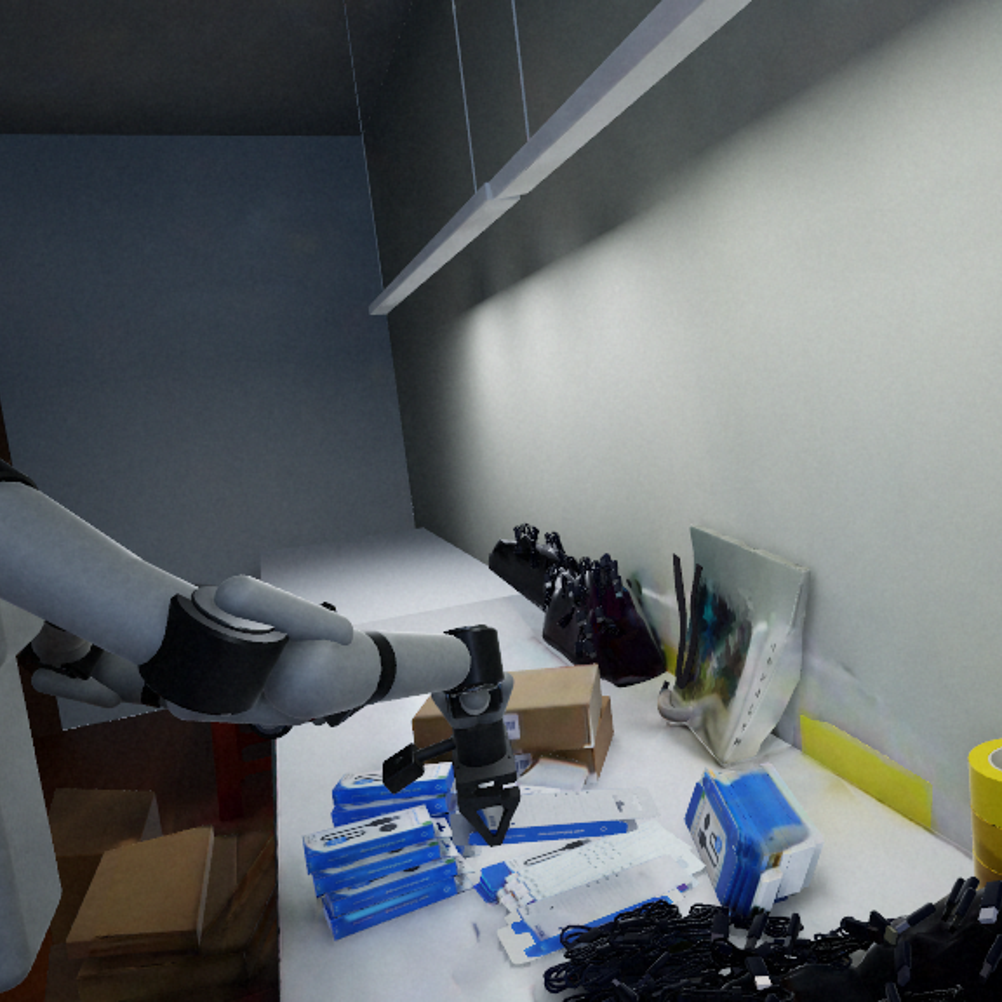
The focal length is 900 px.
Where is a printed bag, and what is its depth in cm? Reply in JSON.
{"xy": [722, 686], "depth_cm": 151.5}
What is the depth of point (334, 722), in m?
1.129
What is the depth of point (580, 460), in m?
2.238
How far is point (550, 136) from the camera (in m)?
1.149
